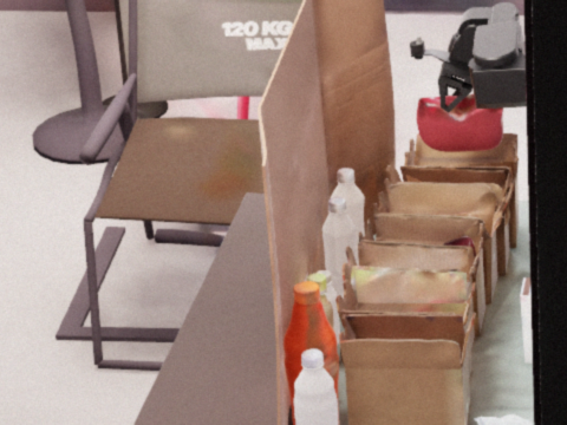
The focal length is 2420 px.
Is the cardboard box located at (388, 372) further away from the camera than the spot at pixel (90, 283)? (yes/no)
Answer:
no
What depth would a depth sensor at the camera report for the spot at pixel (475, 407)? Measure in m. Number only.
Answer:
4.33
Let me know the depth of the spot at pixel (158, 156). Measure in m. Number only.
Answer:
5.63
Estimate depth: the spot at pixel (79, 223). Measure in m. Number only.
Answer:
6.21
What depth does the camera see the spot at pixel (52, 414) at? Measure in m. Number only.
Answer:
5.38
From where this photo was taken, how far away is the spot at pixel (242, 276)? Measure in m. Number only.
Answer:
4.82
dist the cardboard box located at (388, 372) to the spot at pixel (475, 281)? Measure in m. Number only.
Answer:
0.37
